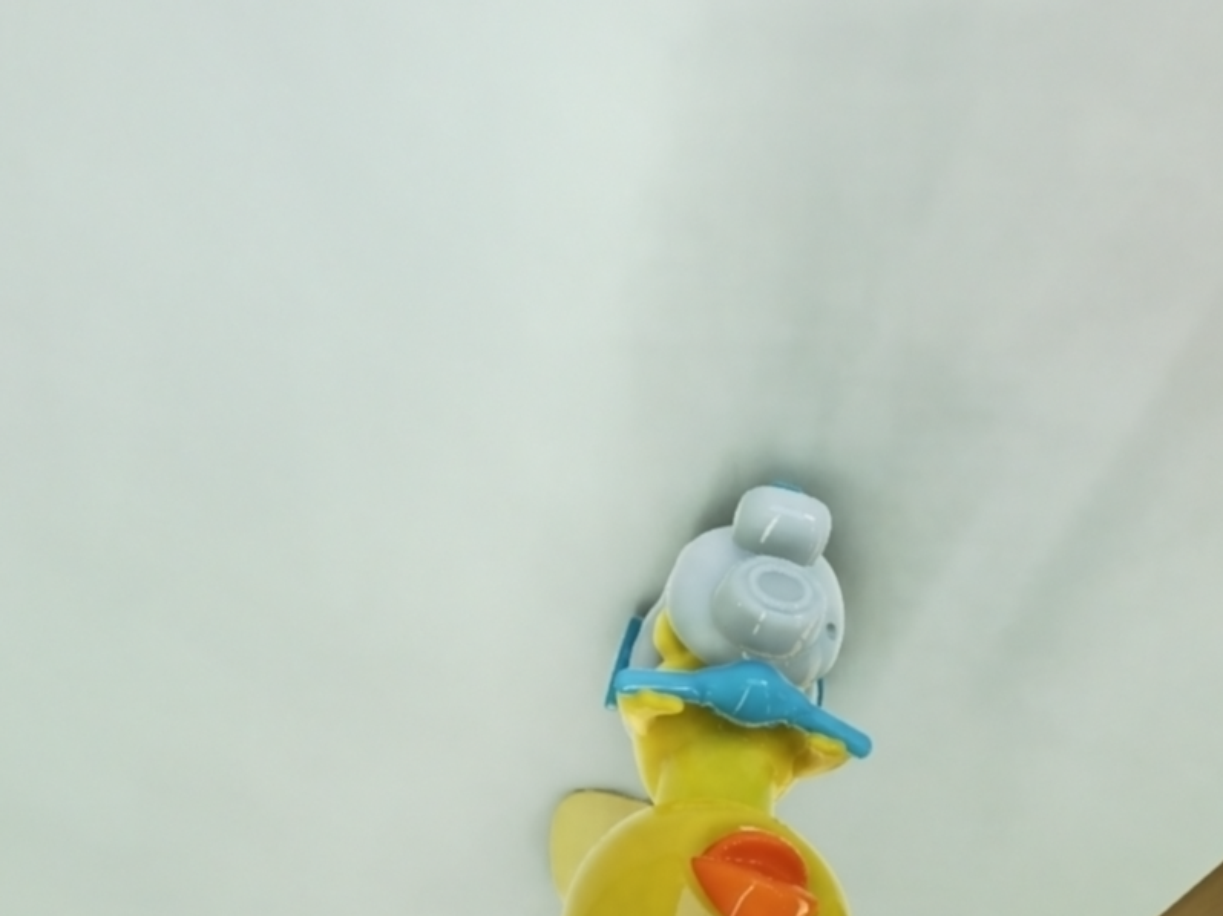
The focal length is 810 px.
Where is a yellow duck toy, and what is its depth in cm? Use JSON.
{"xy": [719, 844], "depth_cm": 13.6}
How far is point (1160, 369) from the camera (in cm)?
17.1
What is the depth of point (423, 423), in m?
0.203
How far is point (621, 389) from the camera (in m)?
0.191
